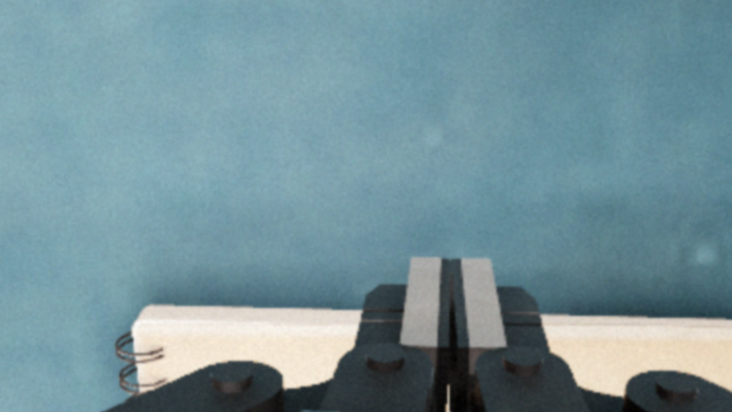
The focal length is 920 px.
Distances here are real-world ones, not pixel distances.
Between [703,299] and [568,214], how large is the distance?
39 mm

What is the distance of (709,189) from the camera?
20.3 cm

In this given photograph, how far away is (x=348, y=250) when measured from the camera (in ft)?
0.707

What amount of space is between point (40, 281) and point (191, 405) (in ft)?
0.430

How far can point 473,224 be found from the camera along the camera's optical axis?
211 mm

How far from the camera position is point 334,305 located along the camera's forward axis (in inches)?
8.70

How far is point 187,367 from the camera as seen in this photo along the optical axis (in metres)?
0.219

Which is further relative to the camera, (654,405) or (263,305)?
(263,305)

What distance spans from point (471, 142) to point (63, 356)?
11.4cm

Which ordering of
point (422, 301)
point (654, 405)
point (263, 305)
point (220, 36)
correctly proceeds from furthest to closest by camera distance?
point (263, 305)
point (220, 36)
point (422, 301)
point (654, 405)

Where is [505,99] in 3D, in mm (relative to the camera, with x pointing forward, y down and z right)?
(200, -23, 30)

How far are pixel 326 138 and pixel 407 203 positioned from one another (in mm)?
23

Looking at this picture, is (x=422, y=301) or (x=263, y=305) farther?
(x=263, y=305)

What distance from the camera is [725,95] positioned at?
0.196 metres

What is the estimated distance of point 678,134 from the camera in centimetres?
20.0

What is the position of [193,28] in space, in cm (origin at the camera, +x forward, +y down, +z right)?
(20.0, -3.8, -3.6)

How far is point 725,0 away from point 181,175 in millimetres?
124

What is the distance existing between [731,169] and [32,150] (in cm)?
15.6

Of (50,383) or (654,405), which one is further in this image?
(50,383)

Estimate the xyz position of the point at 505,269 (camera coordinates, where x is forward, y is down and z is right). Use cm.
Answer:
(21.4, 1.5, 3.3)

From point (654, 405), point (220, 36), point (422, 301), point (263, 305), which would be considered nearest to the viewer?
point (654, 405)

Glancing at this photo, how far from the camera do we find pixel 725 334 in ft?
0.672

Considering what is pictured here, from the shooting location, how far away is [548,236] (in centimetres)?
21.0
